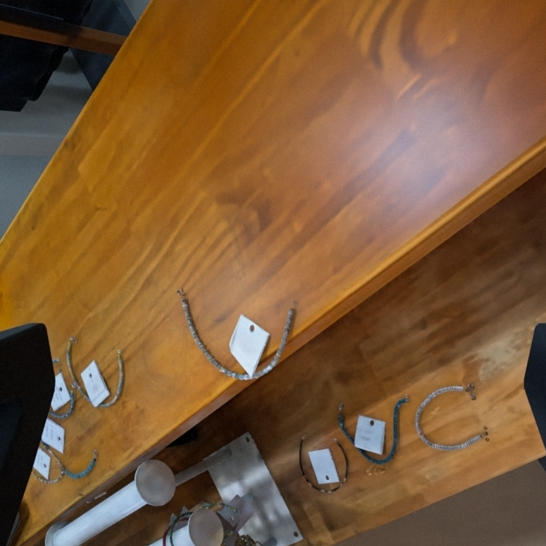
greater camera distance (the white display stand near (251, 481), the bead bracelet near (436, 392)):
The white display stand
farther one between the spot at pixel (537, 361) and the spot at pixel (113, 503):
The spot at pixel (113, 503)
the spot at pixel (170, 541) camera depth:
24.4 inches
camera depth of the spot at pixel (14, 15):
63.3 inches
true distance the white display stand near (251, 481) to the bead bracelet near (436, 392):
11.3 inches
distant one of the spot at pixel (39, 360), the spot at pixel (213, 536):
The spot at pixel (213, 536)
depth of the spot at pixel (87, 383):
23.2 inches
